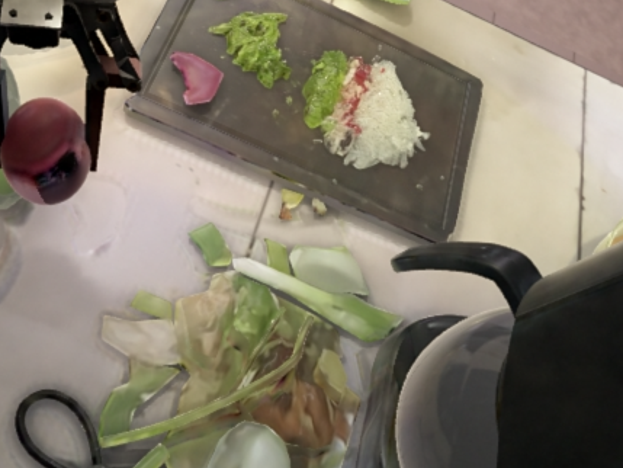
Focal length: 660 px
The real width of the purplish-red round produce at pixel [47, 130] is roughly 5.2 centimetres.
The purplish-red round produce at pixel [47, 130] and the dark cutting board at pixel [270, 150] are 21.8 centimetres apart.
